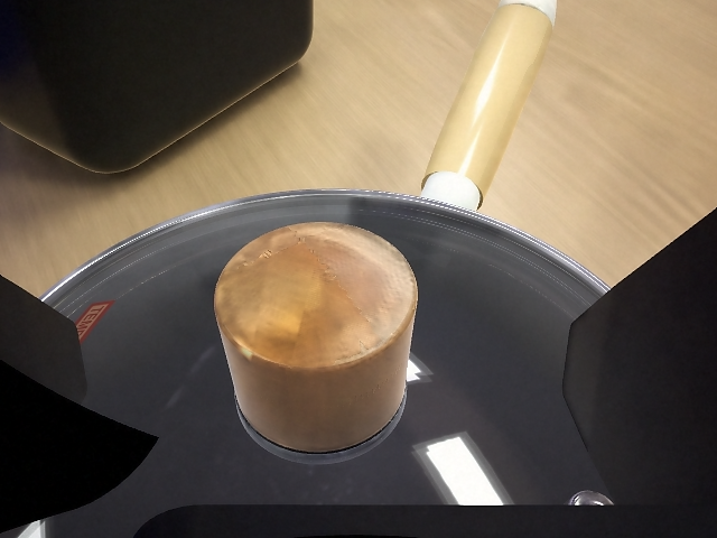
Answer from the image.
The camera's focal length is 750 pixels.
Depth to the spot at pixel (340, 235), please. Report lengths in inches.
about 5.5 inches
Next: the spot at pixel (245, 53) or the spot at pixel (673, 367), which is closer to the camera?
the spot at pixel (673, 367)
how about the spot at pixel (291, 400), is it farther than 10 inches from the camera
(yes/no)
no
